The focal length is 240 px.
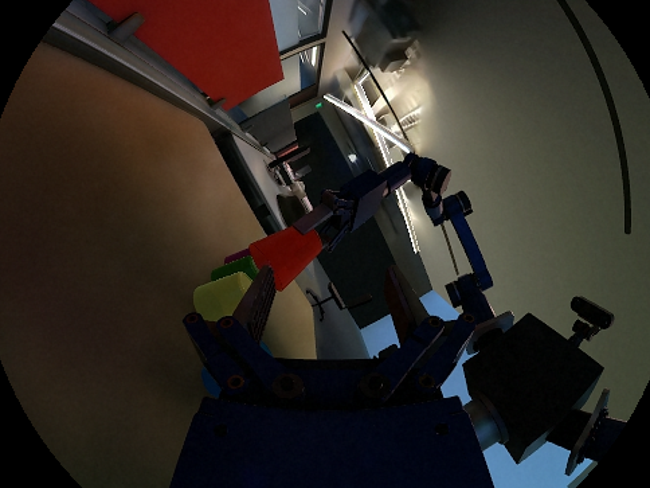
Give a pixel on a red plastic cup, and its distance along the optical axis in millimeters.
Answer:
(289, 245), 309 millimeters

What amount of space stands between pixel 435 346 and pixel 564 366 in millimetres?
553

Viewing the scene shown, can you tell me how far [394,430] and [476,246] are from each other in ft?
2.727

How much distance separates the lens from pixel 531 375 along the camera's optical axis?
0.335 m

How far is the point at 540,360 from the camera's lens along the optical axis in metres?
0.345

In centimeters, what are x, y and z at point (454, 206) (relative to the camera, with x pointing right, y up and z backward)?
(43.9, 12.6, -73.0)

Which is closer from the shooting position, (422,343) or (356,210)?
(422,343)

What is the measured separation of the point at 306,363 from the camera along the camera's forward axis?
0.275 feet

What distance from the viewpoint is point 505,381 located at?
37.0 centimetres

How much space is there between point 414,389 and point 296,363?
0.145ft

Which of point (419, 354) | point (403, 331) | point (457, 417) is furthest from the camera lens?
point (403, 331)

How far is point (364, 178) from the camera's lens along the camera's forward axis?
15.55 inches

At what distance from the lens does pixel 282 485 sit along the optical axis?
3.6 centimetres

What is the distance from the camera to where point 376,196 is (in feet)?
1.346

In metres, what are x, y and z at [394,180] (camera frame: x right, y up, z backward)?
(0.132, 0.120, -0.437)

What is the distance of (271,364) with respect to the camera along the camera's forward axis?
0.078 meters

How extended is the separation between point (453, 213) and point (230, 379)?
832 millimetres

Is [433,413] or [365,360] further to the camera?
[365,360]
